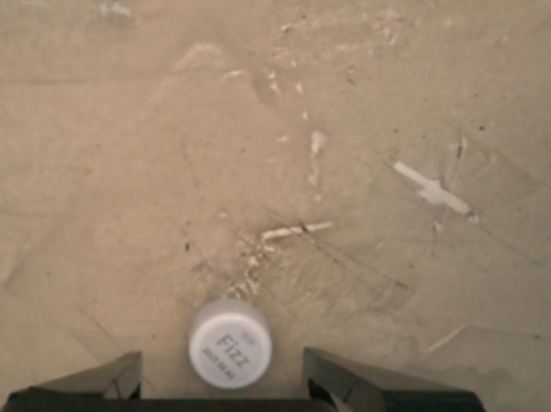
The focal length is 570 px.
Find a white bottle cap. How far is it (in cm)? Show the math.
Pixel: (232, 341)
Edge pixels: (230, 298), (230, 389)
Apparent span = 389 − 298 = 91 px
True span ≈ 3.2 cm
Depth = focal length × true span / apparent span = 570 × 3.2 / 91 = 20.0 cm
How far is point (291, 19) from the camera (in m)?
0.192
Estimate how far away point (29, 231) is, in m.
0.211
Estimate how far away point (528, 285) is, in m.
0.212
